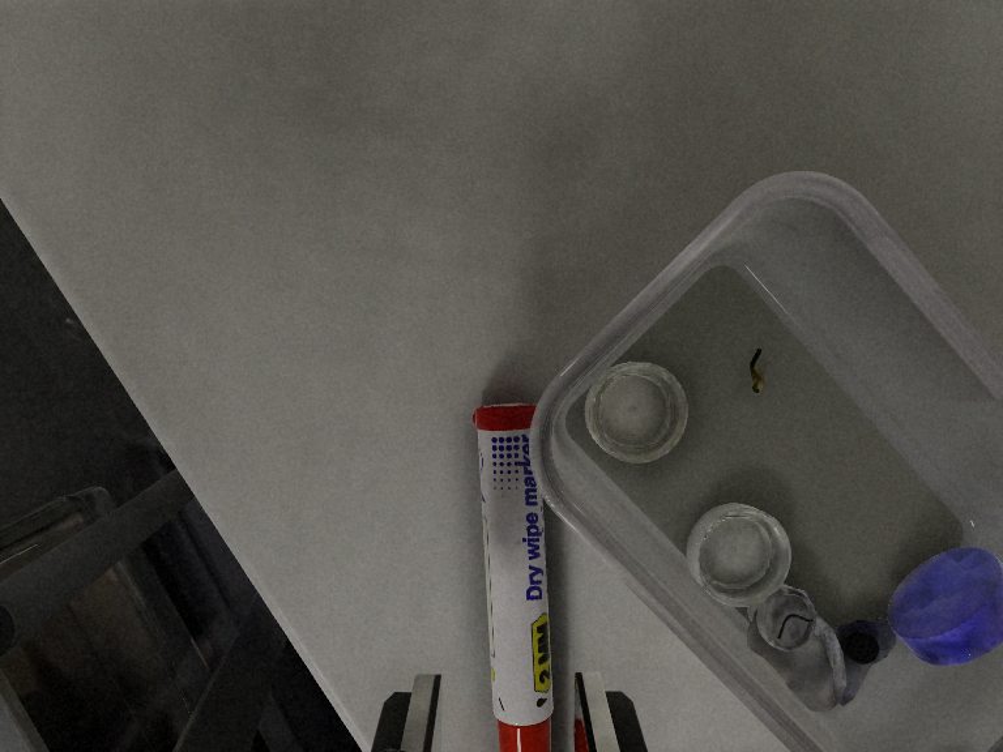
Side to side, the width of the round cap at [635, 397] is about 33 mm.
The image puts the round cap at [635, 397] at a depth of 248 mm.
